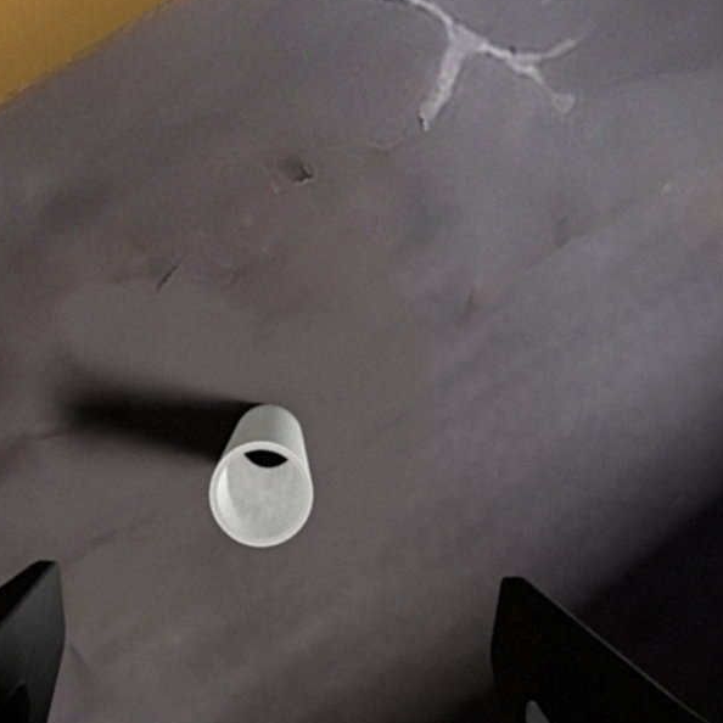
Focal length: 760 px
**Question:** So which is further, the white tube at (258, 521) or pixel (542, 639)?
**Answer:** The white tube at (258, 521).

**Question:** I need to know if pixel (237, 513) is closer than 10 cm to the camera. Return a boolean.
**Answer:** False

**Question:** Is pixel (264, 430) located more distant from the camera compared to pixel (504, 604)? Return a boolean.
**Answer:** True

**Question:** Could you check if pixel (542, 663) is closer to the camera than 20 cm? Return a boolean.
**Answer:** True

